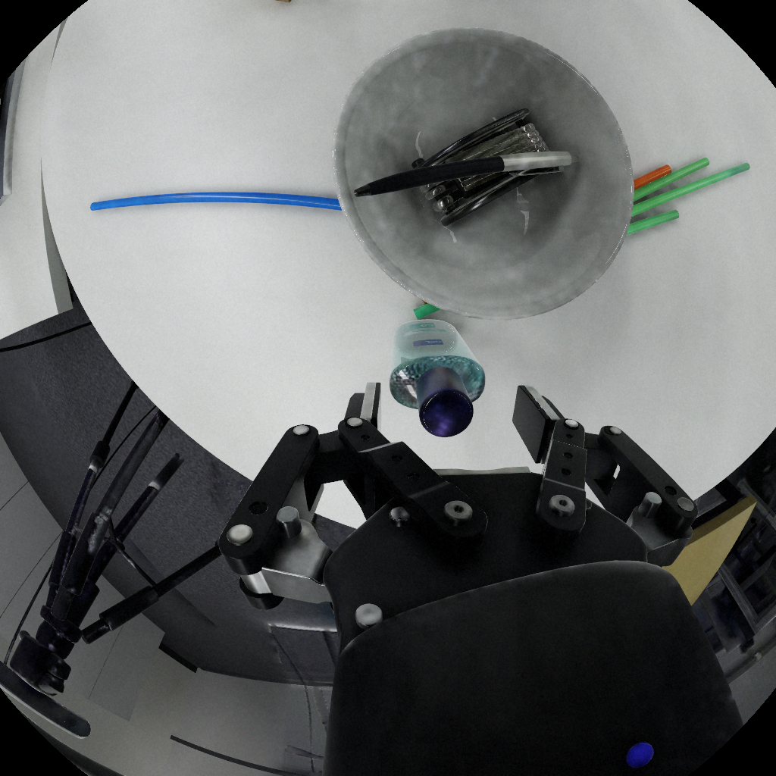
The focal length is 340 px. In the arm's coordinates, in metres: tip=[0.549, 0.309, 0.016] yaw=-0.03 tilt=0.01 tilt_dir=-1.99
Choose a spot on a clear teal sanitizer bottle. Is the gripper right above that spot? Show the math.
Clear teal sanitizer bottle: pixel (417, 339)
Going straight down, the gripper lands at: (445, 394)
Gap right in the picture ≈ -0.015 m
Gap up in the picture ≈ 0.022 m
Picture right, in the arm's axes = (cos(yaw), sin(yaw)) = (cos(-0.03), sin(-0.03)) = (1.000, -0.030)
Picture up, in the arm's axes = (-sin(yaw), cos(yaw)) = (0.030, 1.000)
Move = gap right · picture right + gap up · picture up = -0.015 · (1.000, -0.030) + 0.022 · (0.030, 1.000) = (-0.014, 0.022) m
New position = tip + move = (0.549, 0.309) + (-0.014, 0.022) = (0.535, 0.331) m
Length of the move = √((-0.014)² + 0.022²) = 0.026 m
Lined up (within 0.02 m)? 0.026 ≥ 0.02, so no
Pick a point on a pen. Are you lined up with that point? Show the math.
Pen: pixel (499, 161)
Going straight down, the gripper lands at: (445, 394)
Gap right in the picture ≈ 0.023 m
Gap up in the picture ≈ 0.122 m
Picture right, in the arm's axes = (cos(yaw), sin(yaw)) = (cos(-0.03), sin(-0.03)) = (1.000, -0.030)
Picture up, in the arm's axes = (-sin(yaw), cos(yaw)) = (0.030, 1.000)
Move = gap right · picture right + gap up · picture up = 0.023 · (1.000, -0.030) + 0.122 · (0.030, 1.000) = (0.027, 0.121) m
New position = tip + move = (0.549, 0.309) + (0.027, 0.121) = (0.576, 0.430) m
Length of the move = √(0.027² + 0.121²) = 0.124 m
Lined up (within 0.02 m)? 0.124 ≥ 0.02, so no
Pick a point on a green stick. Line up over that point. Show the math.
Green stick: pixel (638, 208)
Going straight down, the gripper lands at: (445, 394)
Gap right in the picture ≈ 0.160 m
Gap up in the picture ≈ 0.126 m
Picture right, in the arm's axes = (cos(yaw), sin(yaw)) = (cos(-0.03), sin(-0.03)) = (1.000, -0.030)
Picture up, in the arm's axes = (-sin(yaw), cos(yaw)) = (0.030, 1.000)
Move = gap right · picture right + gap up · picture up = 0.160 · (1.000, -0.030) + 0.126 · (0.030, 1.000) = (0.164, 0.121) m
New position = tip + move = (0.549, 0.309) + (0.164, 0.121) = (0.713, 0.430) m
Length of the move = √(0.164² + 0.121²) = 0.204 m
Lined up already (within 0.02 m)? 0.204 ≥ 0.02, so no
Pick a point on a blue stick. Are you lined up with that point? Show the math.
Blue stick: pixel (188, 196)
Going straight down, the gripper lands at: (445, 394)
Gap right in the picture ≈ -0.180 m
Gap up in the picture ≈ 0.123 m
Picture right, in the arm's axes = (cos(yaw), sin(yaw)) = (cos(-0.03), sin(-0.03)) = (1.000, -0.030)
Picture up, in the arm's axes = (-sin(yaw), cos(yaw)) = (0.030, 1.000)
Move = gap right · picture right + gap up · picture up = -0.180 · (1.000, -0.030) + 0.123 · (0.030, 1.000) = (-0.176, 0.128) m
New position = tip + move = (0.549, 0.309) + (-0.176, 0.128) = (0.373, 0.437) m
Length of the move = √((-0.176)² + 0.128²) = 0.218 m
Lined up (within 0.02 m)? 0.218 ≥ 0.02, so no
